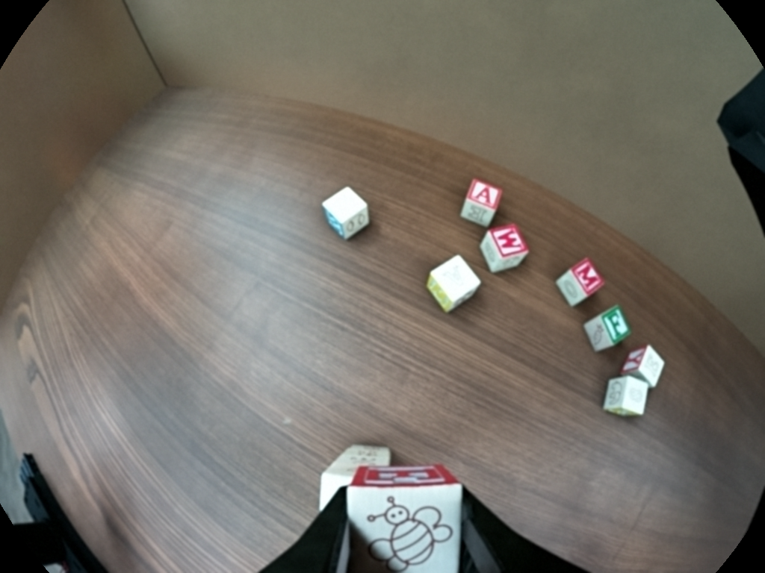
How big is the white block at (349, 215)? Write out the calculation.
Real size ≈ 4.1 cm
Edges: (334, 195), (359, 229)
Apparent size = sqrt((359 - 334)^2 + (229 - 195)^2) = 42 px
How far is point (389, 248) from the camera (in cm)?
28.9
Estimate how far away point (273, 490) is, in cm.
20.6
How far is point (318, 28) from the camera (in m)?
0.262
